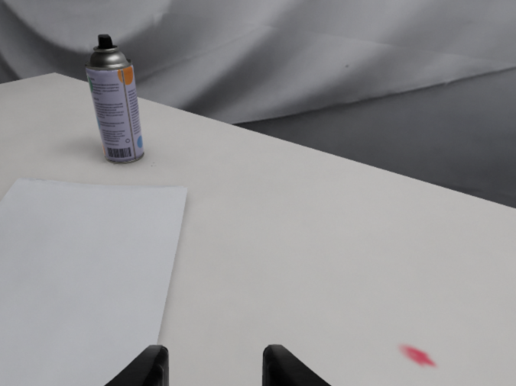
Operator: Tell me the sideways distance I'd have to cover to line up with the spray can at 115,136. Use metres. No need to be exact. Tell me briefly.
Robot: Roughly 0.13 m left for the spray can.
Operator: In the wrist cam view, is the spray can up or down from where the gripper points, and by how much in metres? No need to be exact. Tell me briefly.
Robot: 0.12 m up relative to the gripper axis.
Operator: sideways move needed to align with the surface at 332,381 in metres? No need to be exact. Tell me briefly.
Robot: Around 0.08 m right.
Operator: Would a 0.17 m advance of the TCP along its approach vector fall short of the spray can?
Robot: Yes
